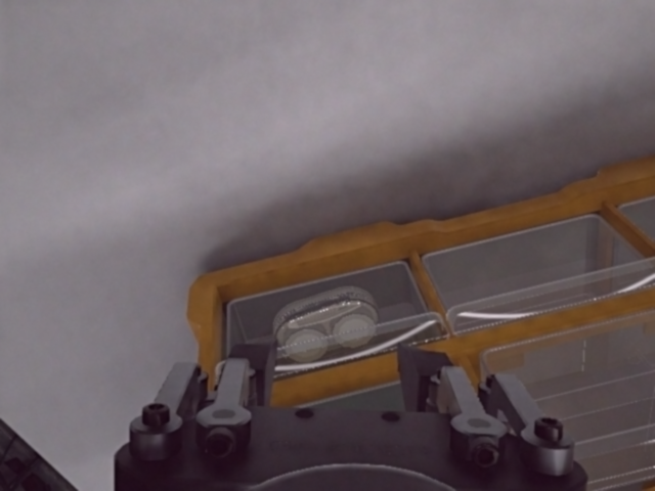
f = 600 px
How far apart, point to point, are pixel (510, 413) and pixel (398, 449)? Answer in centimeters. Just the number.
Answer:
3.0
What is the distance between the camera and pixel (266, 465)? Answer in centimeters. Just the number.
Answer:
11.4
the depth at pixel (398, 449)? Answer in centimeters. Just the number.
Answer:
12.3
Along the viewing direction, how far away is pixel (267, 422)? Answer in centimeters. Just the number.
Answer:
13.3
